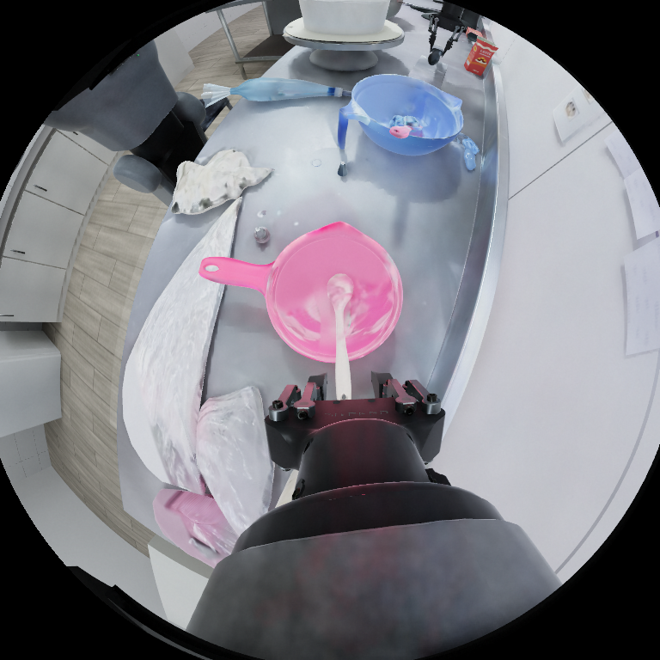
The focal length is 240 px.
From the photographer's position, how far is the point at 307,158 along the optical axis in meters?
0.368

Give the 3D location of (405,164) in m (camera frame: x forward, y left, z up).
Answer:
(0.363, -0.138, 0.305)

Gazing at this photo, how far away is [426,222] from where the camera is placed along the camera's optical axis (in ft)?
1.193

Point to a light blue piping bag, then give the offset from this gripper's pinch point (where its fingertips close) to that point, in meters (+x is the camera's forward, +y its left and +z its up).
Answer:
[277,91], offset (0.099, 0.129, 0.544)

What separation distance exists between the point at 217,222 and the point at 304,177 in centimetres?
17.0

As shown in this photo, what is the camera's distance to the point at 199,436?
346 mm

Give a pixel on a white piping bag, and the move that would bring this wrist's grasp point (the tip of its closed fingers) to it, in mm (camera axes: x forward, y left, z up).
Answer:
[162, 354], offset (120, 305, 1)

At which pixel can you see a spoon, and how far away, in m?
[335,291], 0.345 m

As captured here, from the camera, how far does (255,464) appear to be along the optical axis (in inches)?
12.83

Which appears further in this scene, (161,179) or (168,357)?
(161,179)

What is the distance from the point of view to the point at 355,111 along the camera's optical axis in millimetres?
266

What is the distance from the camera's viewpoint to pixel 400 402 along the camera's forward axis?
11.3cm

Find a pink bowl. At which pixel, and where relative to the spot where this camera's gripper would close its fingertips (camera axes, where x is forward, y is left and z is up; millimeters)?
[302,268], offset (119, 57, 133)

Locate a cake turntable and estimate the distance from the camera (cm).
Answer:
(360, 58), 33.7 cm

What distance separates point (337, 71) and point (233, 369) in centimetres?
73.3

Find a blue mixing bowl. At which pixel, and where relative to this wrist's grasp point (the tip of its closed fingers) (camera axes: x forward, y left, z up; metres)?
(406,100), offset (0.088, -0.137, 0.506)

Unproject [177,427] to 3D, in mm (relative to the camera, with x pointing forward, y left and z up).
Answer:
(343, 265, -169)

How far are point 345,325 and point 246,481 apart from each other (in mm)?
294

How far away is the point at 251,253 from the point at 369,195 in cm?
22.0

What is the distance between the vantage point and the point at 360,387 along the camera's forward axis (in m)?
0.370

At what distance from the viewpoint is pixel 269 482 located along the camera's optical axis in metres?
0.329

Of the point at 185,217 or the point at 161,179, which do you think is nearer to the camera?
the point at 185,217
